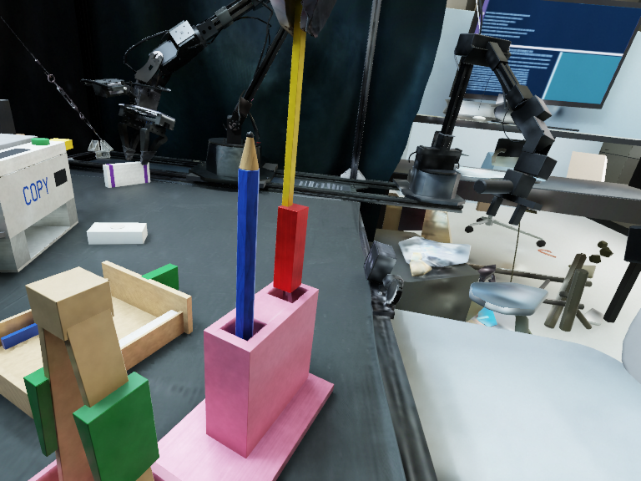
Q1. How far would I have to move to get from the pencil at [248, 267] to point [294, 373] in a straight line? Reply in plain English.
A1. Straight-line distance, the pencil at [248, 267] to point [294, 373]: 112 millimetres.

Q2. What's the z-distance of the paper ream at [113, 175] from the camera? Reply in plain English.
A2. The depth of the paper ream at [113, 175] is 750 millimetres.

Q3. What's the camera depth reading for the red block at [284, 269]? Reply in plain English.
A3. From where the picture was taken, the red block at [284, 269] is about 239 millimetres away.

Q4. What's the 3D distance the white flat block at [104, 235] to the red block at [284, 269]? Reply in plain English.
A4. As the crow flies, the white flat block at [104, 235] to the red block at [284, 269] is 382 millimetres.

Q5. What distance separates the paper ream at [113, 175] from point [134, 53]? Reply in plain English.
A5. The segment joining the paper ream at [113, 175] and point [134, 53] has a length of 402 millimetres.

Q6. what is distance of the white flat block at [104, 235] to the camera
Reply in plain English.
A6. In camera coordinates, the white flat block at [104, 235] has a depth of 495 millimetres.

